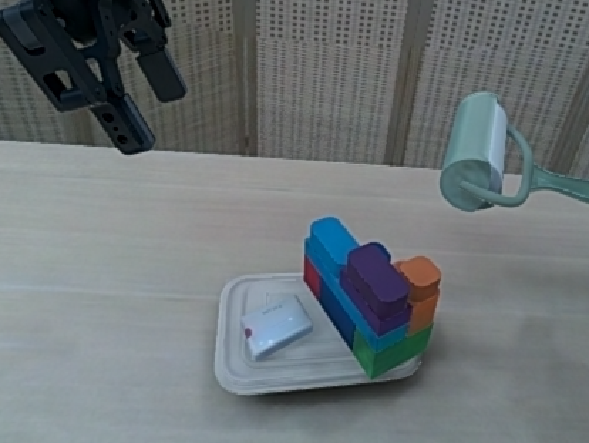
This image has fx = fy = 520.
Camera-to-green lint roller range?
approximately 40.7 cm
How wide is the colourful toy block tower?
approximately 14.5 cm
